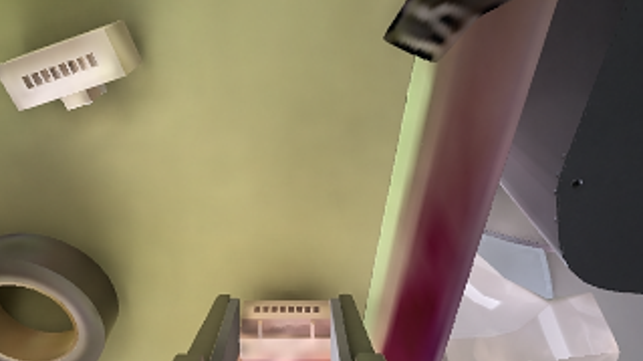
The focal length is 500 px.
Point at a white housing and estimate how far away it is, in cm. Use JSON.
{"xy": [113, 59], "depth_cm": 13.5}
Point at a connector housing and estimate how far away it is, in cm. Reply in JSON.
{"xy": [299, 345], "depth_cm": 16.5}
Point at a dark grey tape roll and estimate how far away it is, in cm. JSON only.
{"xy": [73, 275], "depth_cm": 17.5}
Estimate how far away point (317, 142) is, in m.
0.164
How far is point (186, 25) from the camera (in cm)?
14.6
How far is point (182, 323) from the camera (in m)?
0.203
